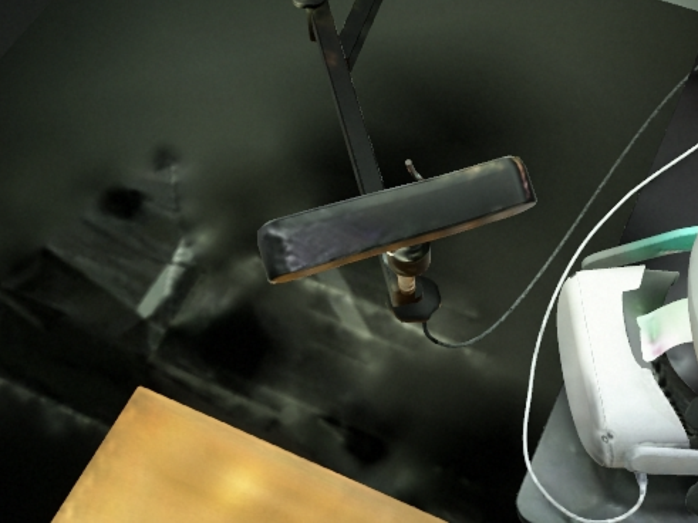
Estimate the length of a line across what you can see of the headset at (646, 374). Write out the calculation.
Real span ≈ 19.7 cm
Edge pixels: (619, 245), (668, 474)
Span in pixels = √((668 - 619)² + (474 - 245)²) = 234 px
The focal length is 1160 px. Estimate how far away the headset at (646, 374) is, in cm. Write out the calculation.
Depth = focal length × real span / span in pixels = 1160 × 19.7 / 234 = 97.7 cm
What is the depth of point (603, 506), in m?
0.960
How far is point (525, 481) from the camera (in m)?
0.972
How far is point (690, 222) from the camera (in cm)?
111.2
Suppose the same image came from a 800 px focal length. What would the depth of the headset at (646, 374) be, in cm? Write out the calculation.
Depth = focal length × real span / span in pixels = 800 × 19.7 / 234 = 67.4 cm
